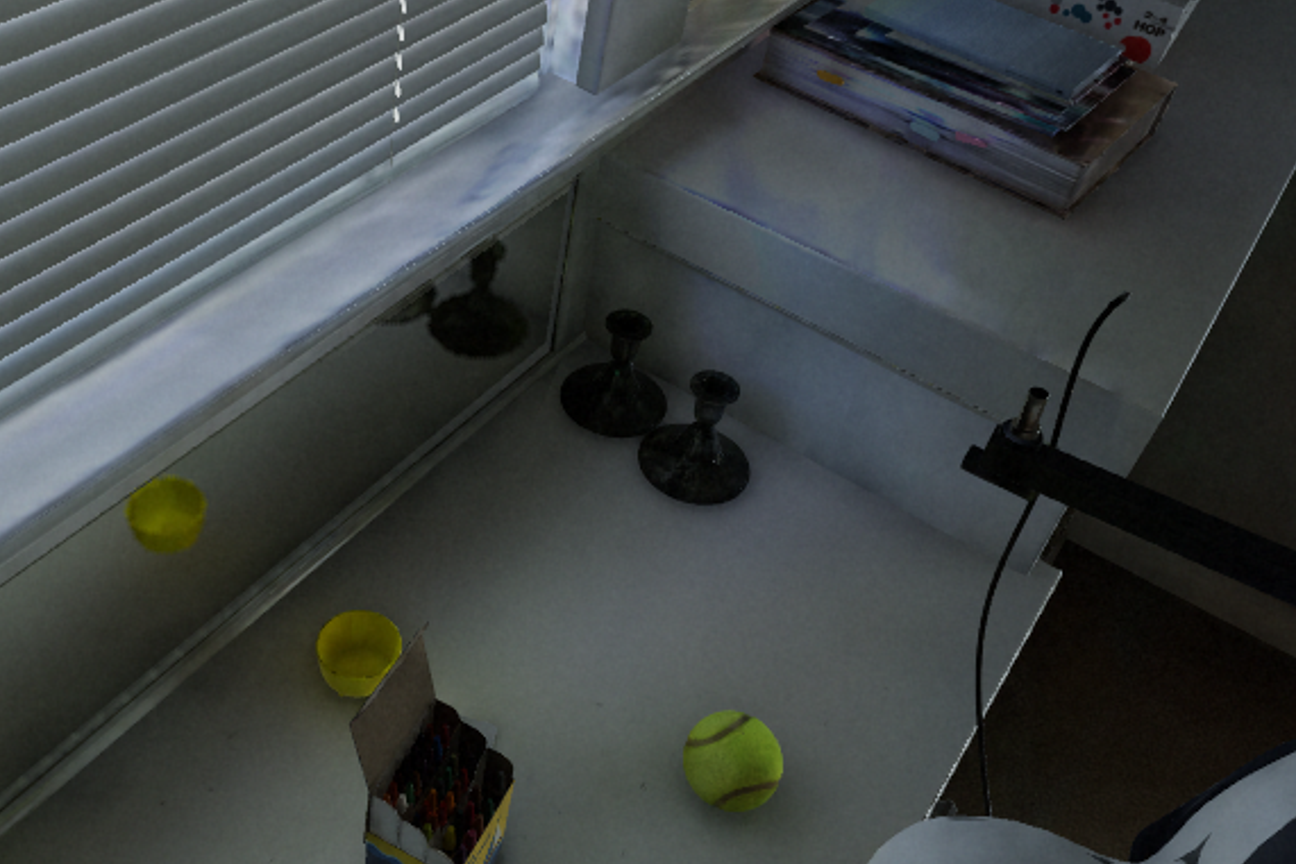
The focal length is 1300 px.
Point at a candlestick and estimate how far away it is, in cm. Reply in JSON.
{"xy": [702, 479], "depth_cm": 106.1}
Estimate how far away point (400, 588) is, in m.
0.97
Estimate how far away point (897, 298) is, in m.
0.95
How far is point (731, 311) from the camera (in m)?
1.08
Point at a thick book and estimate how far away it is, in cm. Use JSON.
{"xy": [940, 116], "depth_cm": 106.9}
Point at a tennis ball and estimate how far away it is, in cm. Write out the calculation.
Position in the image: (745, 758)
Edges: (698, 795), (767, 726)
Span in the image = sqrt((767 - 698)**2 + (795 - 726)**2) = 98 px
Real span ~ 6.2 cm
Depth = focal length * real span / span in the image = 1300 * 6.2 / 98 = 82.2 cm
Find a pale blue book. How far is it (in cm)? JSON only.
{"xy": [990, 26], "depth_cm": 110.8}
